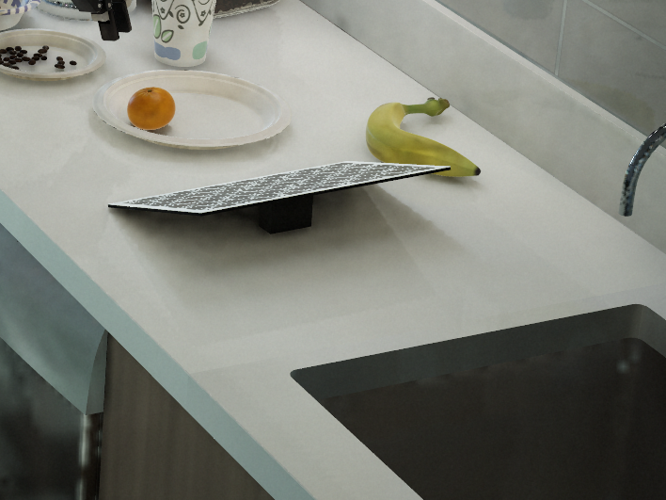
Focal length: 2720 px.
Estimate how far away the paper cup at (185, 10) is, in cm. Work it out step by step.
Actual span ≈ 7.3 cm
Edges: (152, 10), (214, 10)
Apparent span = 214 - 152 = 62 px
Depth = focal length · actual span / apparent span = 2720 · 7.3 / 62 = 320.3 cm
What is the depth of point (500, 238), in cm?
284.7
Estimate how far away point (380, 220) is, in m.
2.869
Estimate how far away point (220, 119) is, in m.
3.089
